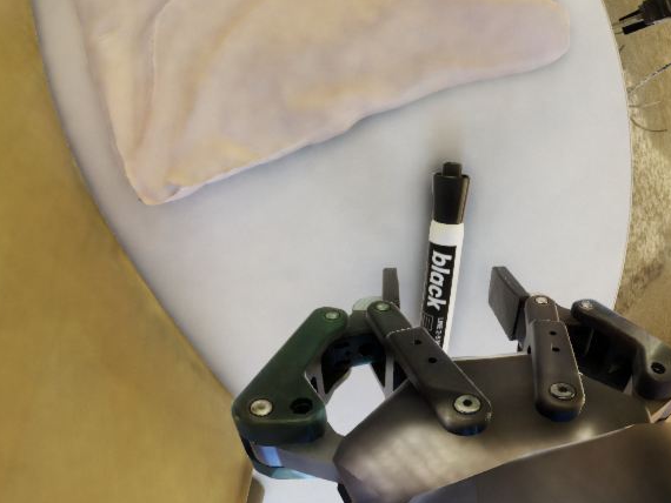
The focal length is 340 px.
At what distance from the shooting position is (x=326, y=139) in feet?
0.526

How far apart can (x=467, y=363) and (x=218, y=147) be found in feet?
0.449

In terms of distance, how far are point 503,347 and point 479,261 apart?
0.219 ft

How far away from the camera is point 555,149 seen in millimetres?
150

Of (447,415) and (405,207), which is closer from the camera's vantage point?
(447,415)

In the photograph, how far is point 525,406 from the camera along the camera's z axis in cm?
6.9

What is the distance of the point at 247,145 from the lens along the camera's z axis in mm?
148

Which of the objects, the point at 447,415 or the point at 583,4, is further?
the point at 583,4

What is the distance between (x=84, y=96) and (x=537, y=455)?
0.890ft

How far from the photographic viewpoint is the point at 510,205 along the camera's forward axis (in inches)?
6.43

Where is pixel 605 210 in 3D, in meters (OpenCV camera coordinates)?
(0.163, -0.022, 0.157)

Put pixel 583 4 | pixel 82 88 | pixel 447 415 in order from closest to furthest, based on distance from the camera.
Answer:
1. pixel 447 415
2. pixel 583 4
3. pixel 82 88

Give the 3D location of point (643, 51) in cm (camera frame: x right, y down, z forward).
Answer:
(97.9, -64.0, 60.9)

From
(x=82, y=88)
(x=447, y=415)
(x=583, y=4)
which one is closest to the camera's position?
(x=447, y=415)

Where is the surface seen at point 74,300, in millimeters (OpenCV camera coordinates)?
(-143, 29, 146)

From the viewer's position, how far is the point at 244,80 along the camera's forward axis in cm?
13.8

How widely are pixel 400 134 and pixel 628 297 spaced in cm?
130.3

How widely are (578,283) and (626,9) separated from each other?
116.5 cm

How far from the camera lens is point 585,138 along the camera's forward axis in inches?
5.69

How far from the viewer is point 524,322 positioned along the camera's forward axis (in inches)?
4.63

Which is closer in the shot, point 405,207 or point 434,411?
point 434,411

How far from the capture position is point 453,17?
121 mm

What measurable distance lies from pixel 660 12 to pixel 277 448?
0.371 metres
